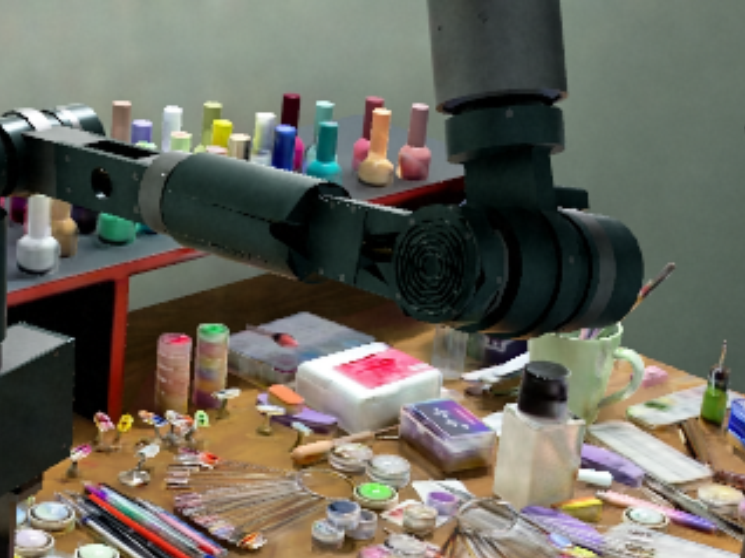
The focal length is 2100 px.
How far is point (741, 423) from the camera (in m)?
1.953
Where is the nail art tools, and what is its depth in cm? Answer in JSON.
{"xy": [563, 545], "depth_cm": 168.0}
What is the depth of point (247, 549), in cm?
170.5
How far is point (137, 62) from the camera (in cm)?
210.6
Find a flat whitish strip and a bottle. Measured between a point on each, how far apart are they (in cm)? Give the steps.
Flat whitish strip: pixel (638, 446), depth ≈ 193.3 cm
Bottle: pixel (535, 479), depth ≈ 179.4 cm
Offset in the image plane ≈ 11.8 cm
Depth offset = 193.3 − 179.4 = 13.9 cm
Total distance = √(offset in the image plane² + depth offset²) = √(11.8² + 13.9²) = 18.2 cm
